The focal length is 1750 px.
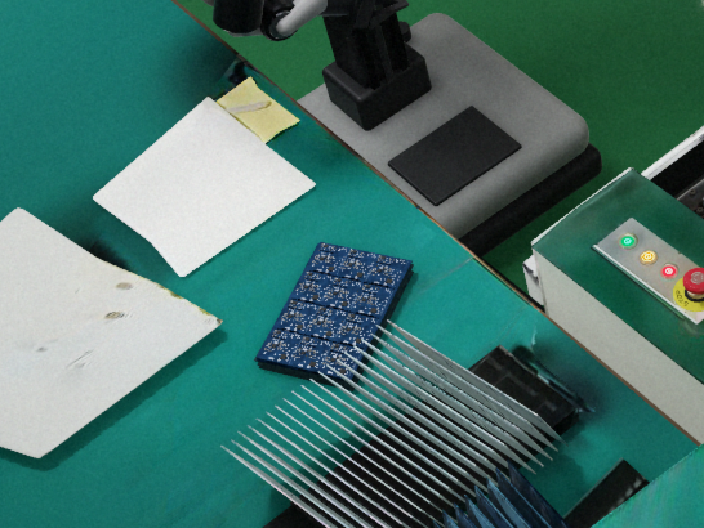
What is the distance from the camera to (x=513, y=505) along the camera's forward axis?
1864mm

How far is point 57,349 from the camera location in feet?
7.522

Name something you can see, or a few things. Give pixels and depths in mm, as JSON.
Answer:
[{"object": "white sheet", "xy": [44, 332], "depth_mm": 2316}, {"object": "racked grey panel", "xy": [508, 453], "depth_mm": 1993}, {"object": "blue circuit board panel", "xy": [308, 358], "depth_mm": 2198}]

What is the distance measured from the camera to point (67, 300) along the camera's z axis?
234.5cm

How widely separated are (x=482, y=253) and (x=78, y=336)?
1.065 m

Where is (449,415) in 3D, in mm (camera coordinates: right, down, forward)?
(115, 178, 2059)

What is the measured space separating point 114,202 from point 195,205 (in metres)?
0.124

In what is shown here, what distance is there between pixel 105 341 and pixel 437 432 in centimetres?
49.6

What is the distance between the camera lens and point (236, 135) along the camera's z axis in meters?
2.511

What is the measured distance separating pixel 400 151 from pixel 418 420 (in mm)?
1172

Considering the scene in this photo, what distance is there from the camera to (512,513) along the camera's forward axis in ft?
6.023

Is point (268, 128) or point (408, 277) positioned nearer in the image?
point (408, 277)

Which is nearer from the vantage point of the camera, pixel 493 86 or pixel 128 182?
pixel 128 182

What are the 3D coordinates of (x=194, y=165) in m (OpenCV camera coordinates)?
(-0.225, -0.141, 2.490)

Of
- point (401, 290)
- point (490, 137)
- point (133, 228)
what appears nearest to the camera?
point (401, 290)

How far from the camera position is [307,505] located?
2.040 metres

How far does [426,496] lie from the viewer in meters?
2.021

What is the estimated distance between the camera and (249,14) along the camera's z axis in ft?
7.326
